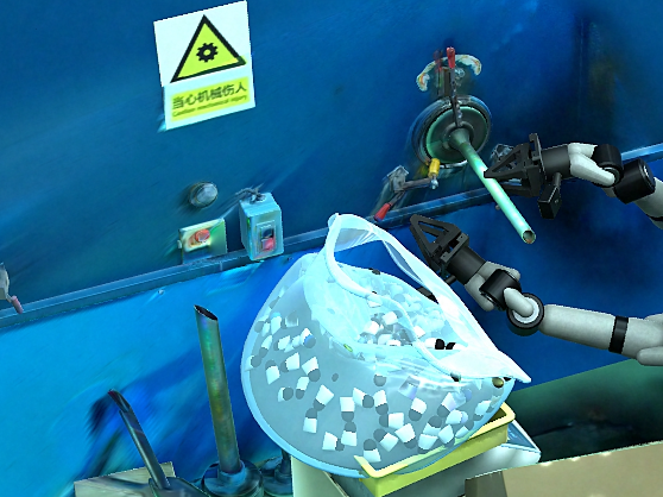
I need to know if the light blue switch box located at (258, 215) is closer than 830 centimetres to the camera.
Answer: Yes.
How far from the camera would you say the spot at (309, 176) is? Round it.
Answer: 383 centimetres.
camera to the dark scoop located at (162, 489) distance pls
Round it.
Answer: 396 centimetres.
How far is the light blue switch box located at (258, 215) away from the dark scoop located at (162, 489)? Round it.
Answer: 54 centimetres.
If you stretched a string from the spot at (246, 264) straight to the metal tube stand located at (234, 475), how long would it be? Round it.
Answer: 41 centimetres.
How far from the camera would you say the spot at (261, 239) is? Round it.
Answer: 380 centimetres.
The metal tube stand located at (234, 475): more than 200 centimetres from the lens or not?
Answer: Yes.
What's the depth of the spot at (233, 58) in this frame? Round it.
Answer: 363 centimetres.
